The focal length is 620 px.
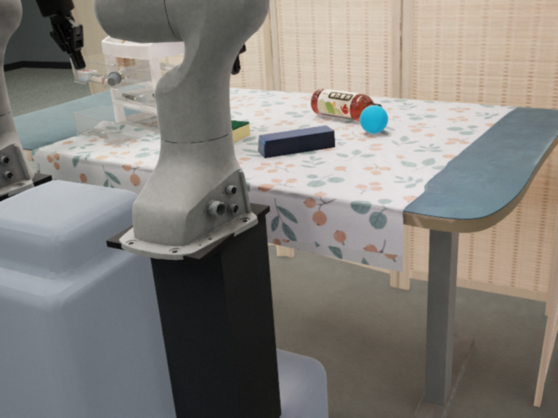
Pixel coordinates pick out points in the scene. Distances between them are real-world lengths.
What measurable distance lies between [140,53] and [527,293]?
1.37 metres

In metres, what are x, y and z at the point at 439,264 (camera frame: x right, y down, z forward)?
(0.368, 0.127, 1.410)

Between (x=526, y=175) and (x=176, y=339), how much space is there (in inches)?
26.52

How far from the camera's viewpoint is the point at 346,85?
6.580 ft

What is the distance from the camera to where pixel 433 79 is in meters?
1.83

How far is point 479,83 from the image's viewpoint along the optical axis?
5.844 ft

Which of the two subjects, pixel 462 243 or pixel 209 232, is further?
pixel 462 243

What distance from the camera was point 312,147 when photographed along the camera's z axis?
4.251 ft

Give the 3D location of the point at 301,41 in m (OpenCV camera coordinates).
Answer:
(0.076, -0.558, 2.055)

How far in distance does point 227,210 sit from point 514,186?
489 mm

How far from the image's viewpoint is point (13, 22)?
1.08 m

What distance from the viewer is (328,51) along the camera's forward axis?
6.570ft

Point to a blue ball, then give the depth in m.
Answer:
(371, 124), 1.356 m

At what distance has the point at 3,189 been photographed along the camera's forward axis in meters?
1.16

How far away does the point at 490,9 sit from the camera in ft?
5.56

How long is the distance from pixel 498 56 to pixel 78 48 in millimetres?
1121

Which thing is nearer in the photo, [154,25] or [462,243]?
[154,25]

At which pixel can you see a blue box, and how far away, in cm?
[326,138], 130.0 cm

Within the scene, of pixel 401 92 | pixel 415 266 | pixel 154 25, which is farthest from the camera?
pixel 415 266
